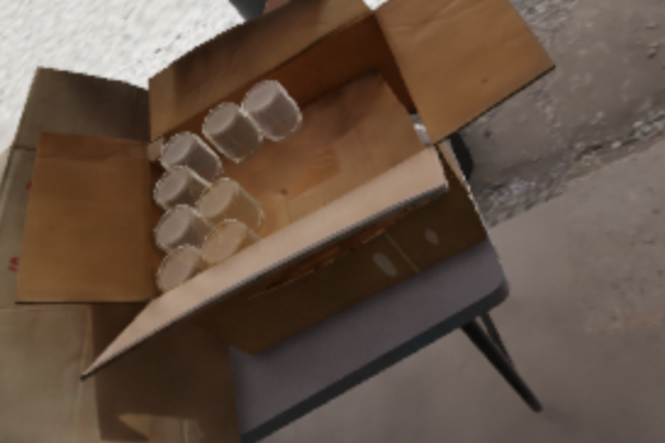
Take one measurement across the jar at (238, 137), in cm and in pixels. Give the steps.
True size ≈ 8.4 cm
Opposite edges: (212, 110), (256, 155)
Apparent size = √((256 - 212)² + (155 - 110)²) = 63 px
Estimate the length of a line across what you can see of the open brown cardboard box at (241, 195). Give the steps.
True size ≈ 56.7 cm
Opposite edges: (41, 304), (535, 38)
Apparent size = √((535 - 41)² + (304 - 38)²) = 561 px
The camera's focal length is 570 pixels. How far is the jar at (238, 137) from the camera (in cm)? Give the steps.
Depth = focal length · true size / apparent size = 570 · 8.4 / 63 = 76.0 cm
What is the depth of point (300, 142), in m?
0.766
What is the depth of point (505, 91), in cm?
54.0
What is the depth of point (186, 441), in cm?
67.7
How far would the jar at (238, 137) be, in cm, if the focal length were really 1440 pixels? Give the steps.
Depth = focal length · true size / apparent size = 1440 · 8.4 / 63 = 192.0 cm
